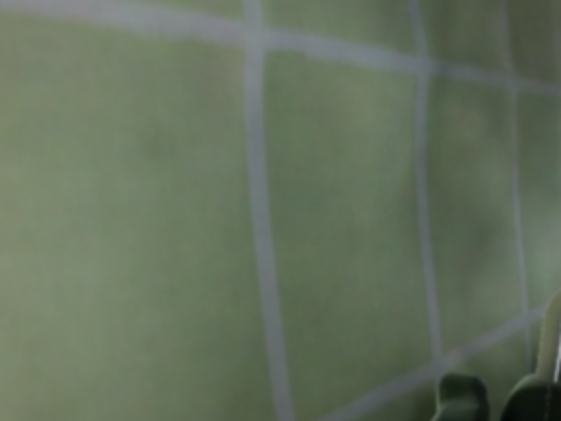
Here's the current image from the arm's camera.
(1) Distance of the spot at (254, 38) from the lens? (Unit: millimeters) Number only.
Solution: 92
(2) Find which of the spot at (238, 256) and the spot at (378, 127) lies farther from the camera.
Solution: spot at (378, 127)
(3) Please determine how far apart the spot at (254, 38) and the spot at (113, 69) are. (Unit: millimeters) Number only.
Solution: 20
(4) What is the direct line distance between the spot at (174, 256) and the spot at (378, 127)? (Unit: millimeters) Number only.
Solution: 43
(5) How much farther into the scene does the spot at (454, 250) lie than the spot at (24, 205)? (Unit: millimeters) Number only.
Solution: 62
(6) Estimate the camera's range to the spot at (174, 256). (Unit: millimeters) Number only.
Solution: 82
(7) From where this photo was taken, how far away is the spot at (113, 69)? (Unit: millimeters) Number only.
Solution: 77
